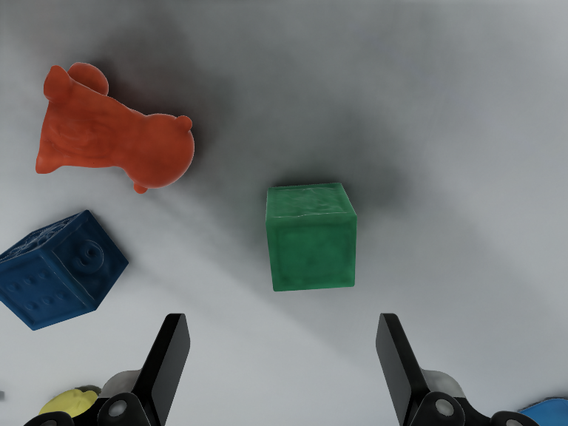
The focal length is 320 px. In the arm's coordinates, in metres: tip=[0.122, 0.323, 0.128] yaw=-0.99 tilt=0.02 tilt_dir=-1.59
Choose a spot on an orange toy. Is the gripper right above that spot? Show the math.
Orange toy: at (150, 157)
Going straight down, the gripper lands at: (281, 252)
Error right in the image ≈ -0.076 m
Error up in the image ≈ 0.056 m
Image right, in the arm's axes = (cos(yaw), sin(yaw)) = (cos(-0.99), sin(-0.99)) = (0.549, -0.836)
Image up, in the arm's axes = (-sin(yaw), cos(yaw)) = (0.836, 0.549)
Move = error right × image right + error up × image up = -0.076 × (0.549, -0.836) + 0.056 × (0.836, 0.549) = (0.005, 0.094) m
Goal = tip + move = (0.122, 0.323) + (0.005, 0.094) = (0.127, 0.417) m
Length of the move = √(0.005² + 0.094²) = 0.094 m
Lined up (within 0.02 m)? 0.094 ≥ 0.02, so no
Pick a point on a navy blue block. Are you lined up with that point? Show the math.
Navy blue block: at (72, 246)
Going straight down, the gripper lands at: (281, 252)
Error right in the image ≈ -0.143 m
Error up in the image ≈ -0.008 m
Image right, in the arm's axes = (cos(yaw), sin(yaw)) = (cos(-0.99), sin(-0.99)) = (0.549, -0.836)
Image up, in the arm's axes = (-sin(yaw), cos(yaw)) = (0.836, 0.549)
Move = error right × image right + error up × image up = -0.143 × (0.549, -0.836) + (-0.008) × (0.836, 0.549) = (-0.085, 0.115) m
Goal = tip + move = (0.122, 0.323) + (-0.085, 0.115) = (0.037, 0.438) m
Length of the move = √((-0.085)² + 0.115²) = 0.143 m
Lined up (within 0.02 m)? 0.143 ≥ 0.02, so no
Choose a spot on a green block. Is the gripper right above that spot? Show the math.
Green block: at (311, 239)
Going straight down, the gripper lands at: (281, 252)
Error right in the image ≈ 0.019 m
Error up in the image ≈ 0.008 m
Image right, in the arm's axes = (cos(yaw), sin(yaw)) = (cos(-0.99), sin(-0.99)) = (0.549, -0.836)
Image up, in the arm's axes = (-sin(yaw), cos(yaw)) = (0.836, 0.549)
Move = error right × image right + error up × image up = 0.019 × (0.549, -0.836) + 0.008 × (0.836, 0.549) = (0.017, -0.011) m
Goal = tip + move = (0.122, 0.323) + (0.017, -0.011) = (0.139, 0.312) m
Length of the move = √(0.017² + (-0.011)²) = 0.02025 m
Lined up (within 0.02 m)? 0.02025 ≥ 0.02, so no
